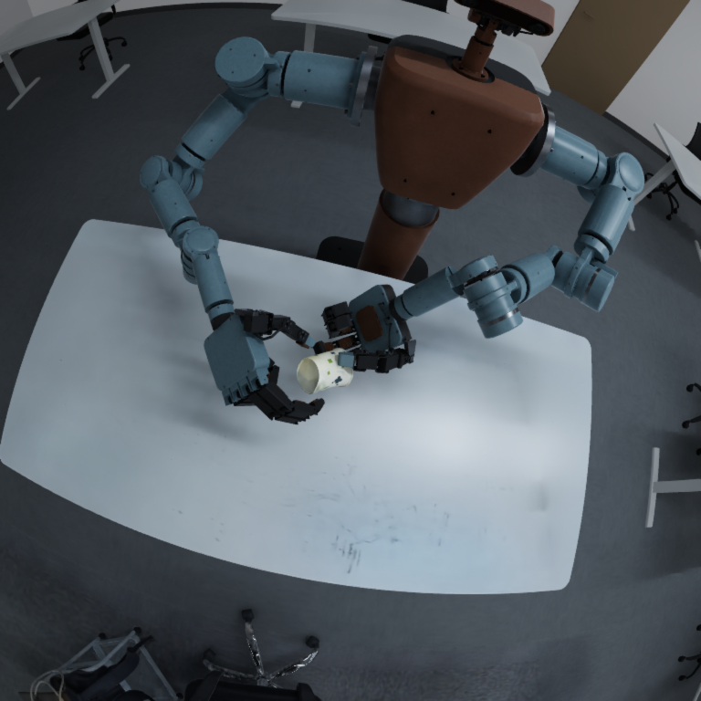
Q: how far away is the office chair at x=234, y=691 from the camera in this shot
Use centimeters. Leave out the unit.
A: 75.0
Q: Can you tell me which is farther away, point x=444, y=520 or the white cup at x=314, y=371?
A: point x=444, y=520
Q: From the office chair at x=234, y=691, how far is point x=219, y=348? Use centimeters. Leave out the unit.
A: 112.2
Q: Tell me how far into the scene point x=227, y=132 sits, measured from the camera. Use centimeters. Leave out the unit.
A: 62.0
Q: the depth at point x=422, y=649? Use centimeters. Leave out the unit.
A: 125.8
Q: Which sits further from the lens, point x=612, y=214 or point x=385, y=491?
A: point x=385, y=491
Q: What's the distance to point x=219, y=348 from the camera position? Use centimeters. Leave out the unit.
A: 52.9
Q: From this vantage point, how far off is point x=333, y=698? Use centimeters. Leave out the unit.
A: 112.8
